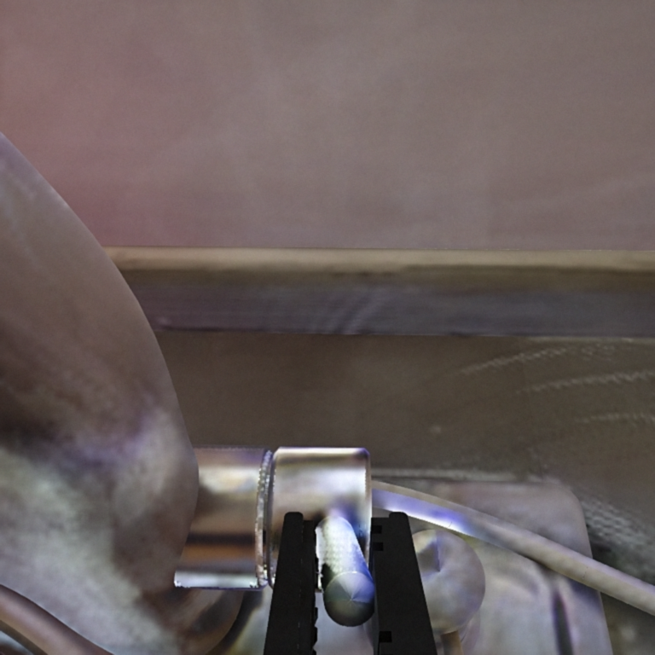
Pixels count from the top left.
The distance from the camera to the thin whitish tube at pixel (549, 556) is 23.2 centimeters.
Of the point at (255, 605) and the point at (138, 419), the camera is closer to the point at (138, 419).
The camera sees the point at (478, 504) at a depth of 26.3 centimeters.
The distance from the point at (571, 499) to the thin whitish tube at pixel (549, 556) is 4.0 centimeters.
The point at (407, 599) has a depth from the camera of 11.2 centimeters.
